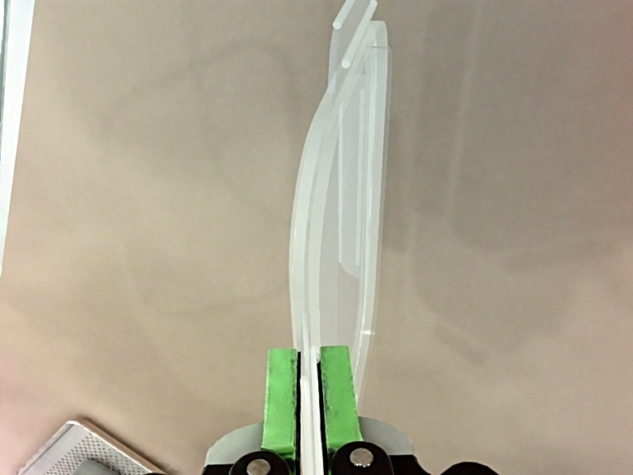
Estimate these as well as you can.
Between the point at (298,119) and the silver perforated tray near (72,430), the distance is 529 millimetres.
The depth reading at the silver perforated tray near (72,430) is 674 millimetres.
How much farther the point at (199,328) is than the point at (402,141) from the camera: 163 millimetres.
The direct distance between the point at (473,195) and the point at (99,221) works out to 273 millimetres.
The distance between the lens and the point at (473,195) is 321 millimetres.
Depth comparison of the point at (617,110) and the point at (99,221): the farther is the point at (99,221).
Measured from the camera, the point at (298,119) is 325 millimetres away.
